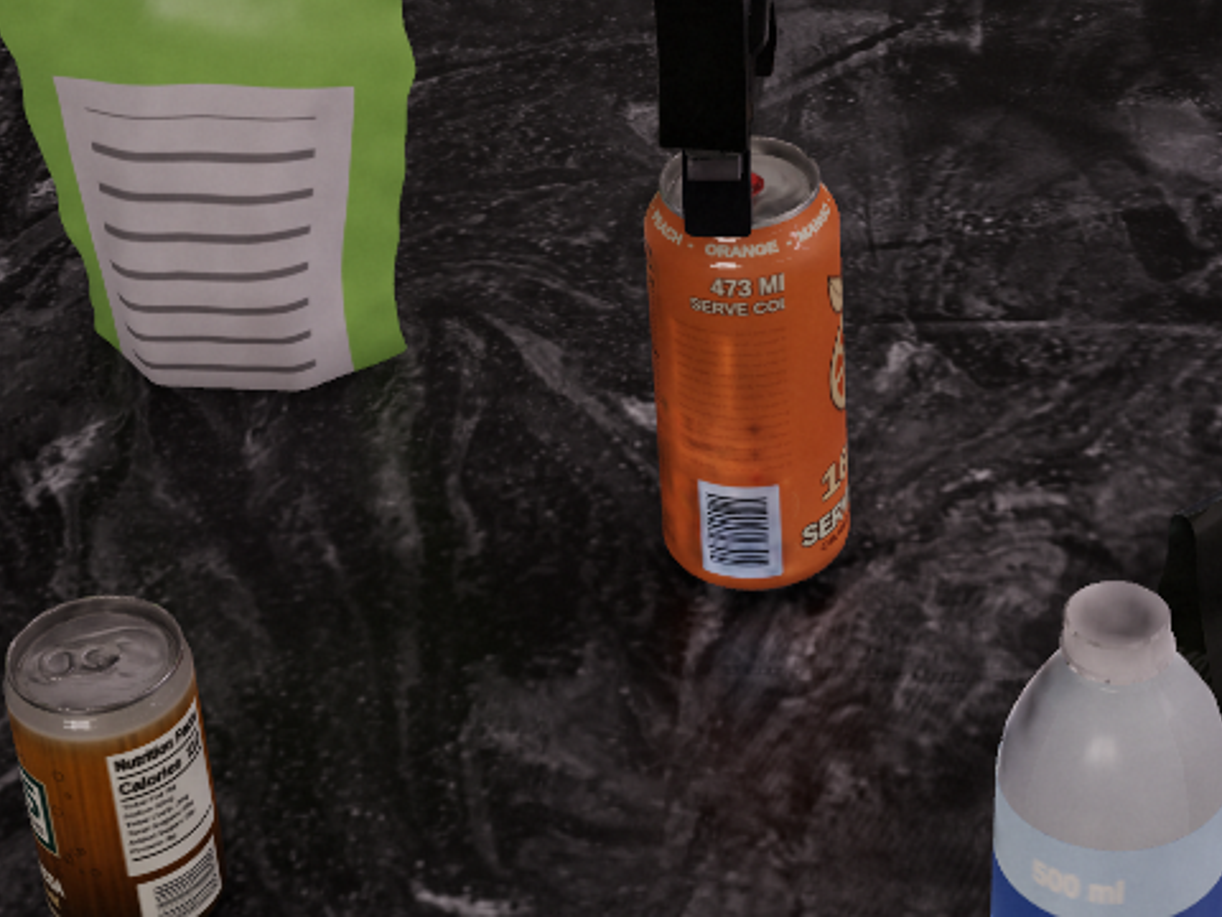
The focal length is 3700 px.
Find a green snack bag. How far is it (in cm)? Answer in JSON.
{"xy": [204, 217], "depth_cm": 136.3}
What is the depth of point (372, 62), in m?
1.34
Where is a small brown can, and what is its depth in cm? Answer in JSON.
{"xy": [123, 844], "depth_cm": 114.0}
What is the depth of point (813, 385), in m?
1.26
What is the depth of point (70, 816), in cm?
113.4
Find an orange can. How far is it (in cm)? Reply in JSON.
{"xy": [765, 350], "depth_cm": 123.7}
